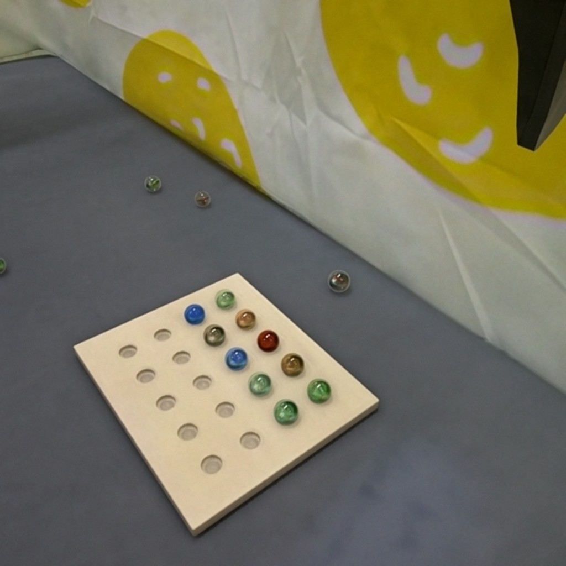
**i need the depth for the dark red marble at (271, 343)
[inches]**
Approx. 13.0 inches

**Please tell me the depth of the smoky brown marble at (219, 334) as seen from the camera. [inches]**
Approx. 13.1 inches

**Point (549, 565) vs the ochre marble at (295, 366), which is nearer the lens?**
Point (549, 565)

**Determine whether the green marble at (286, 417) is positioned at a distance of less than 20 inches from the camera. Return a boolean.**
True

